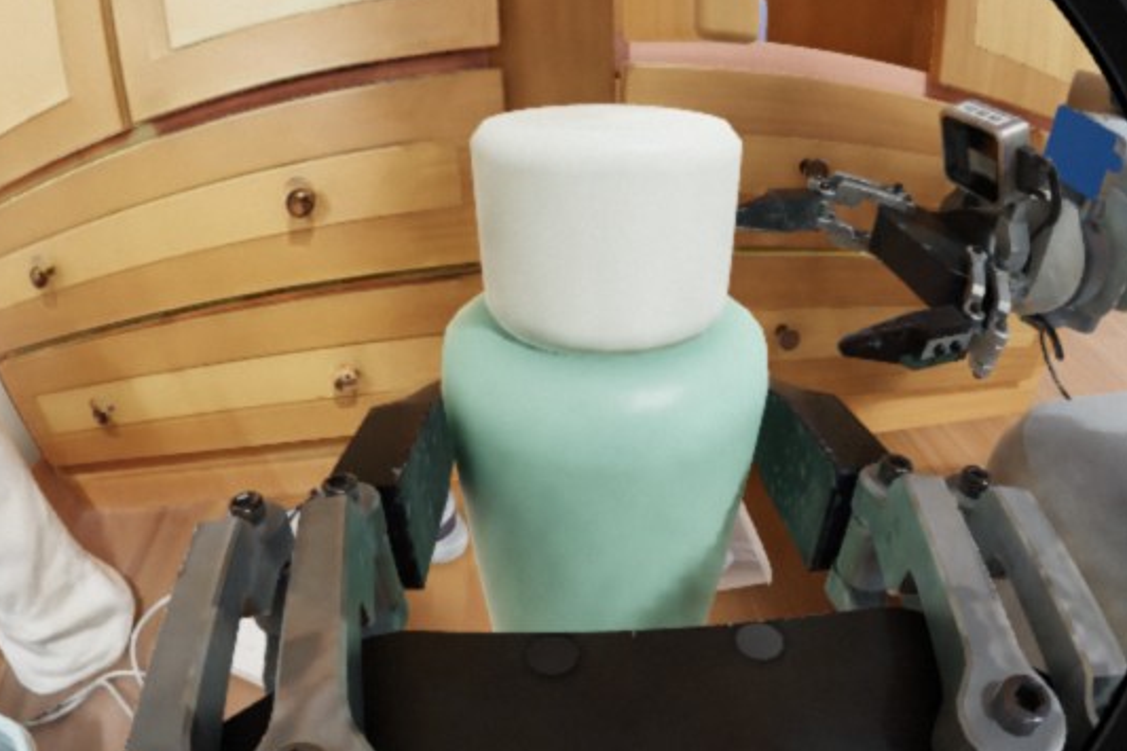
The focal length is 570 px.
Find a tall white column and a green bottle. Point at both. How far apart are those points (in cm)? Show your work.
Tall white column: pixel (3, 572), depth: about 35.8 cm
Green bottle: pixel (635, 309), depth: about 7.9 cm
Difference across the image: about 60.0 cm
Depth difference = 35.8 - 7.9 = 27.9 cm
Straight-line distance = sqrt(difference across the image^2 + depth difference^2) = sqrt(60.0^2 + 27.9^2) = 66.2 cm
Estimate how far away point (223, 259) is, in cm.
49.6
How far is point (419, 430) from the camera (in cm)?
9.1
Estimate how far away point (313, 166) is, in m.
0.457
